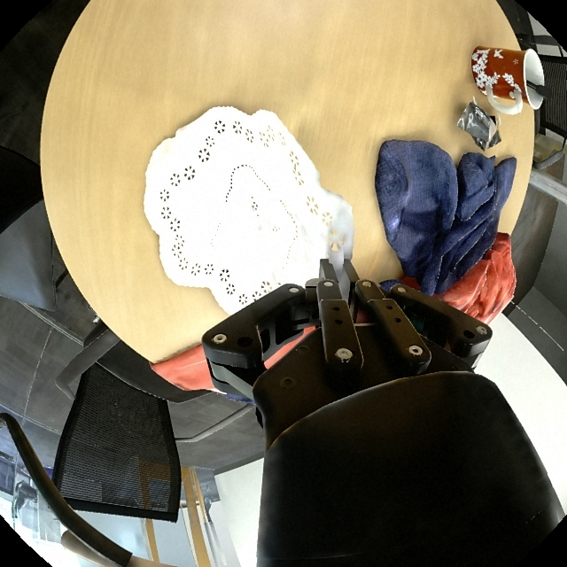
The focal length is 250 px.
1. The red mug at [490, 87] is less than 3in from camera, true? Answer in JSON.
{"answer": false}
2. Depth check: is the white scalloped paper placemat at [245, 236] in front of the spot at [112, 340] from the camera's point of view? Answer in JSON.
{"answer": true}
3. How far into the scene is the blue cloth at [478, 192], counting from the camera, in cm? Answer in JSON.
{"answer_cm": 28.7}
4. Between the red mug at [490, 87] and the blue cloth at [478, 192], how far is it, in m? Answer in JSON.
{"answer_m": 0.171}
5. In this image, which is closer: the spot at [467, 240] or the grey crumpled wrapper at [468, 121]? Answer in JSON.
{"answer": "grey crumpled wrapper at [468, 121]"}
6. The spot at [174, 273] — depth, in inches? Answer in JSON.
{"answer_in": 10.3}
